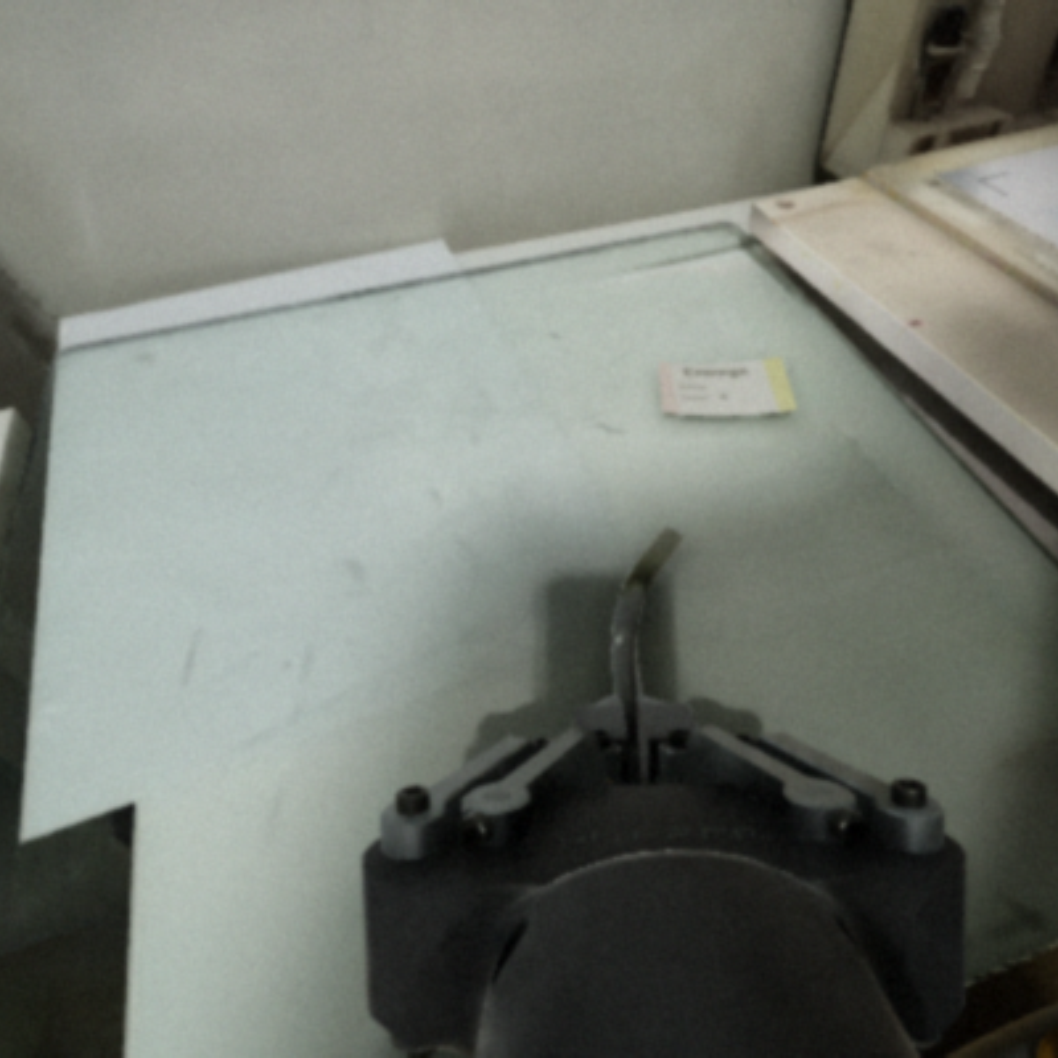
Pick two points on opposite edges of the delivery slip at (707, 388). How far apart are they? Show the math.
Physical size ≈ 5.8 cm
Edge pixels: (661, 391), (790, 384)
Size in pixels = √((790 - 661)² + (391 - 384)²) = 129 px
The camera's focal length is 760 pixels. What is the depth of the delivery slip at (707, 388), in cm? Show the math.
Depth = focal length × physical size / size in pixels = 760 × 5.8 / 129 = 34.2 cm
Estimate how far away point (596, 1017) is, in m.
0.066
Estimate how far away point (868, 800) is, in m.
0.121
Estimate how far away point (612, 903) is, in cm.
8.2
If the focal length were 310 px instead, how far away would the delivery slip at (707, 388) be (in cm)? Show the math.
Depth = focal length × physical size / size in pixels = 310 × 5.8 / 129 = 13.9 cm
